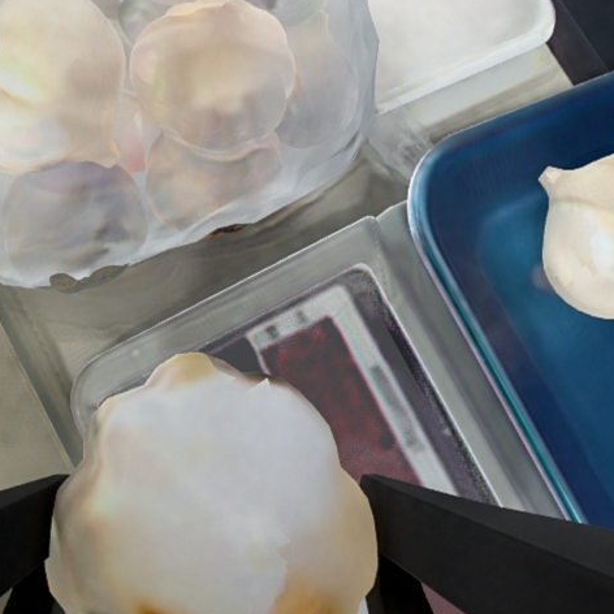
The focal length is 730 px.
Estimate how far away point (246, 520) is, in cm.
8.5
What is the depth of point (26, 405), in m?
0.24
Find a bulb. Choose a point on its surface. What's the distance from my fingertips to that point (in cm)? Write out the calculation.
Where the fingertips would meet: at (216, 511), depth ≈ 11.8 cm
Bulb: at (186, 552), depth ≈ 8.8 cm
Ahead = object depth - fingertip depth = 8.8 - 11.8 = -3.0 cm
Right of the fingertips ≈ -0.4 cm
Down from the fingertips ≈ -0.4 cm
Total distance = sqrt(ahead^2 + right^2 + down^2) = sqrt((-3.0)^2 + (-0.4)^2 + (-0.4)^2) = 3.1 cm
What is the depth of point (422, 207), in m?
0.18
